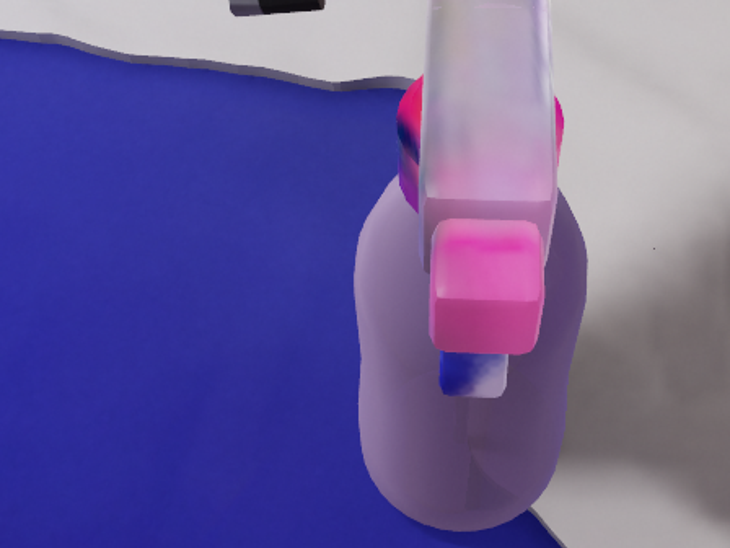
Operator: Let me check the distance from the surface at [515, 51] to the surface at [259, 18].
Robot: Straight line: 27.3 cm.
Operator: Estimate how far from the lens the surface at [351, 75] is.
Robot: That's 40.6 cm.
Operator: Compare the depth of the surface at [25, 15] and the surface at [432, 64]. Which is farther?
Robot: The surface at [25, 15] is the farther one.
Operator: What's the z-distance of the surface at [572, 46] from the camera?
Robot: Roughly 40.1 cm from the viewpoint.
